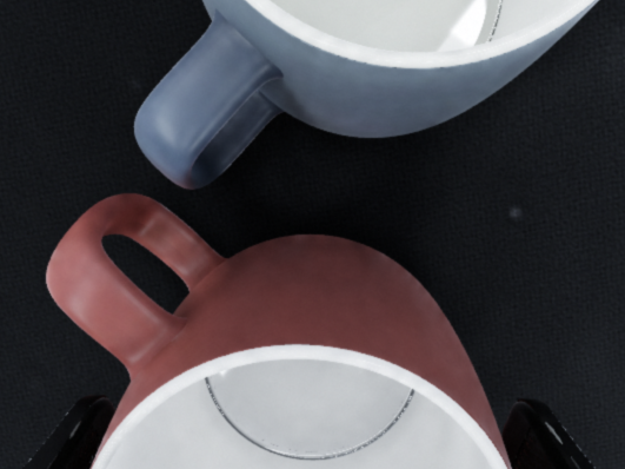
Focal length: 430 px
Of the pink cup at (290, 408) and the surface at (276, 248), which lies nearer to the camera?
surface at (276, 248)
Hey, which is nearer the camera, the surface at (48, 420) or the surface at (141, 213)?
surface at (141, 213)
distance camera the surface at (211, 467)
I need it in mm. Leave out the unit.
143
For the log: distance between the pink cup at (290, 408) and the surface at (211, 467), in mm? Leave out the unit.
31
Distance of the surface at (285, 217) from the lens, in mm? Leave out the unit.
156
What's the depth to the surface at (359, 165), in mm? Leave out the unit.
152
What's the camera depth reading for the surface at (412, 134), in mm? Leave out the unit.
149
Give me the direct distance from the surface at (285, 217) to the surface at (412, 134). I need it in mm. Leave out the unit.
54
